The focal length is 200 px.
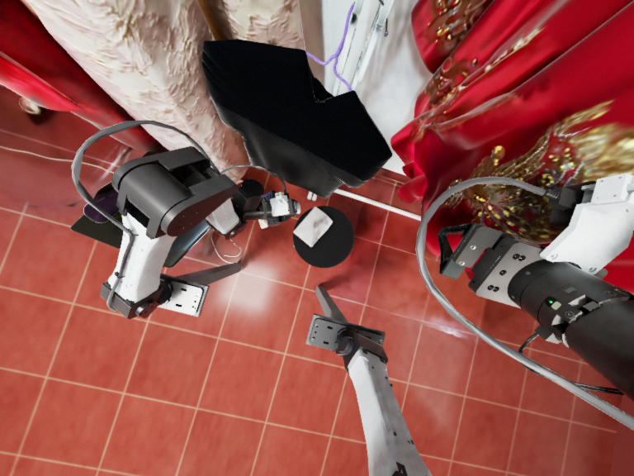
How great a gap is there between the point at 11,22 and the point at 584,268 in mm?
773

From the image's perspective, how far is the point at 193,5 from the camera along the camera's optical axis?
31.3cm

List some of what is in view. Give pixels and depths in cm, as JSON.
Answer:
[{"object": "purple hanger", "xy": [335, 55], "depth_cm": 30.9}, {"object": "white rack", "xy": [363, 65], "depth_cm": 30.2}, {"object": "rectangular slab", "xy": [310, 222], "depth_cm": 78.6}, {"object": "black garment", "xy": [269, 108], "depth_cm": 41.1}, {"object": "black stool", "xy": [328, 256], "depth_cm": 80.6}]

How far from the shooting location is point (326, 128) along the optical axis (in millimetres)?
422

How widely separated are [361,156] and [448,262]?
32.9cm

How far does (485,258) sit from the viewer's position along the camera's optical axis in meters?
0.210

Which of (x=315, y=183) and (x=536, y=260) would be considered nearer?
(x=536, y=260)

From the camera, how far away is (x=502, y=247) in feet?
0.643

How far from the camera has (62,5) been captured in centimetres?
24.2

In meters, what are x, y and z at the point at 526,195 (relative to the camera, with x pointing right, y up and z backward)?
(0.297, 0.060, -0.288)

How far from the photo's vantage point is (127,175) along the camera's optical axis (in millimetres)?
250

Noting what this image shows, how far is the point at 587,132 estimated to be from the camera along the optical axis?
0.223 m

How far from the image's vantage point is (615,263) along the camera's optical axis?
28.7 centimetres

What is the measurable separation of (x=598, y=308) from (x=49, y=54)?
2.509 ft

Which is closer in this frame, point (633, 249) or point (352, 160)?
point (633, 249)

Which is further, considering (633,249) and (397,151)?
(397,151)

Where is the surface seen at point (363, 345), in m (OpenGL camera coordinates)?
(0.096, -0.219, -0.416)

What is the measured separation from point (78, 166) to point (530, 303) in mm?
470
